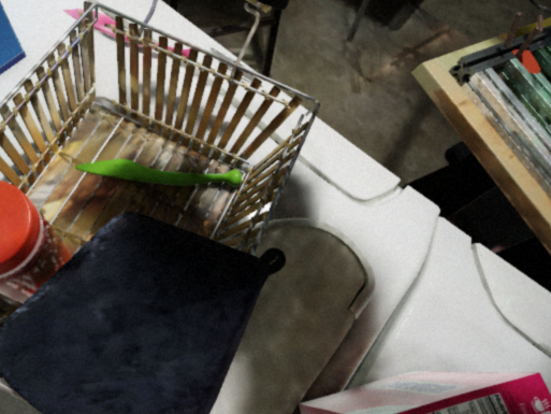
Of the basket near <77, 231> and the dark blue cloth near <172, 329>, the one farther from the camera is the basket.
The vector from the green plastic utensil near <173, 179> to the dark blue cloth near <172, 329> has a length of 18.6 cm.
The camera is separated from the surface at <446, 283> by 47.7 cm.
